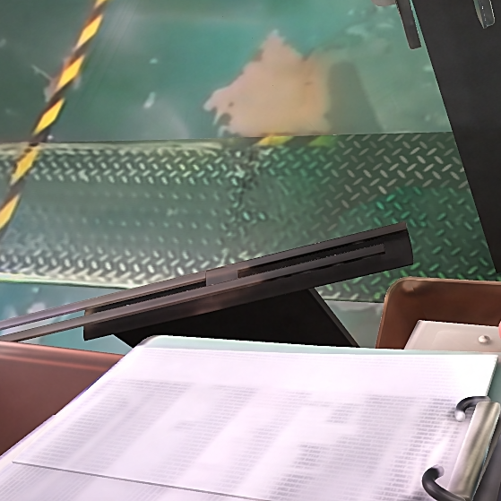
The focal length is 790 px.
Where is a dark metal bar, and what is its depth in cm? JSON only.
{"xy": [321, 263], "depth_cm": 108.9}
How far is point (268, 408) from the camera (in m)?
0.54
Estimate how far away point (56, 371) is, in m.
1.08
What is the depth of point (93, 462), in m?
0.52
